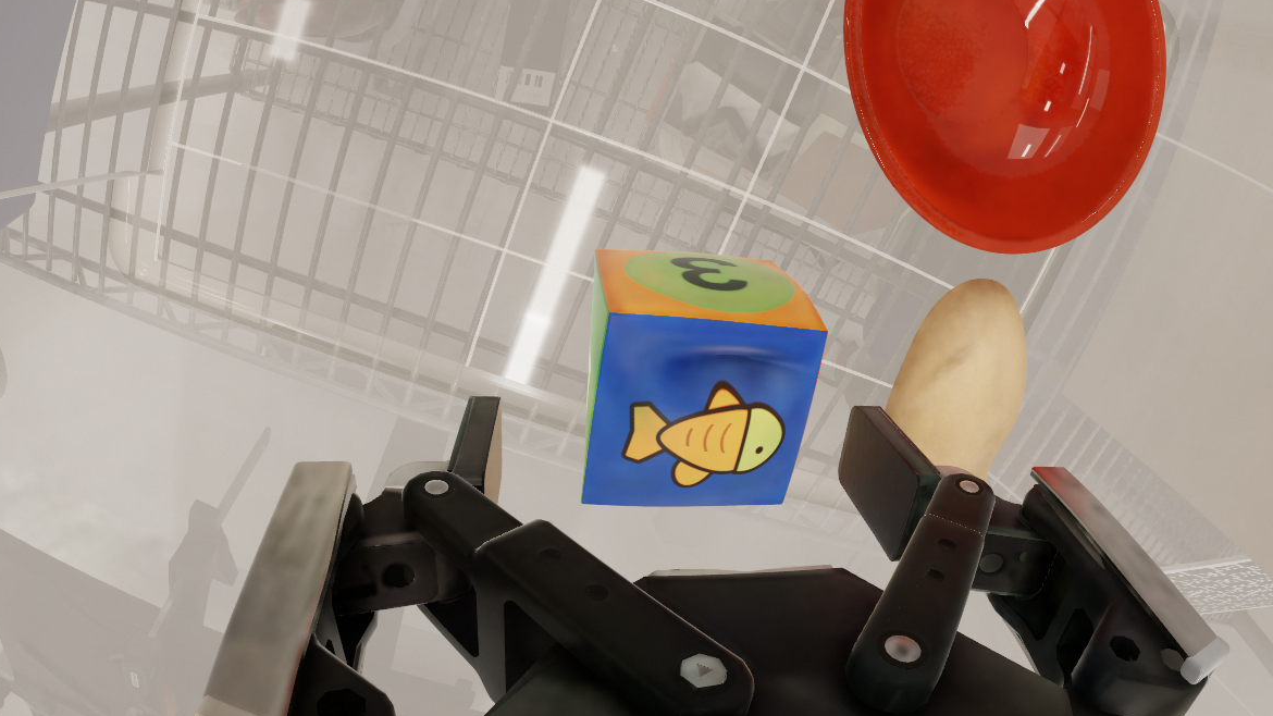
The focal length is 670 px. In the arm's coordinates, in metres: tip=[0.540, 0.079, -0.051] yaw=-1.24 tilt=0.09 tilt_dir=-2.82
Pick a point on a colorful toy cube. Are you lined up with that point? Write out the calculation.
Colorful toy cube: pixel (737, 344)
Spot straight below the gripper: (653, 341)
Gap right in the picture ≈ 0.028 m
Gap up in the picture ≈ -0.001 m
Picture right, in the arm's axes = (cos(yaw), sin(yaw)) = (cos(-1.24), sin(-1.24)) = (0.325, -0.946)
Picture up, in the arm's axes = (-sin(yaw), cos(yaw)) = (0.946, 0.325)
Move = gap right × picture right + gap up × picture up = 0.028 × (0.325, -0.946) + (-0.001) × (0.946, 0.325) = (0.008, -0.027) m
New position = tip + move = (0.540, 0.079) + (0.008, -0.027) = (0.548, 0.052) m
Length of the move = √(0.008² + (-0.027)²) = 0.028 m
Lined up (within 0.02 m)? 0.028 ≥ 0.02, so no
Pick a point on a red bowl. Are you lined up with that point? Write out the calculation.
Red bowl: pixel (1049, 7)
Spot straight below the gripper: (653, 341)
Gap right in the picture ≈ 0.179 m
Gap up in the picture ≈ 0.140 m
Picture right, in the arm's axes = (cos(yaw), sin(yaw)) = (cos(-1.24), sin(-1.24)) = (0.325, -0.946)
Picture up, in the arm's axes = (-sin(yaw), cos(yaw)) = (0.946, 0.325)
Move = gap right × picture right + gap up × picture up = 0.179 × (0.325, -0.946) + 0.140 × (0.946, 0.325) = (0.191, -0.124) m
New position = tip + move = (0.540, 0.079) + (0.191, -0.124) = (0.731, -0.045) m
Length of the move = √(0.191² + (-0.124)²) = 0.228 m
Lined up (within 0.02 m)? 0.228 ≥ 0.02, so no
